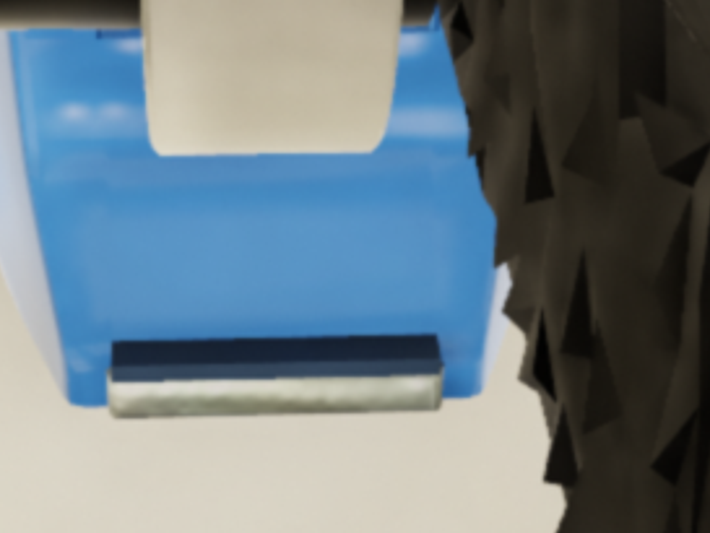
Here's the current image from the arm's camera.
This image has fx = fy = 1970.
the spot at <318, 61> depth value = 9 cm
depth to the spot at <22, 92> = 14 cm
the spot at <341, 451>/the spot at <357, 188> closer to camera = the spot at <357, 188>
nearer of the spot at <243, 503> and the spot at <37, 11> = the spot at <37, 11>
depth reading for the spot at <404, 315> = 15 cm
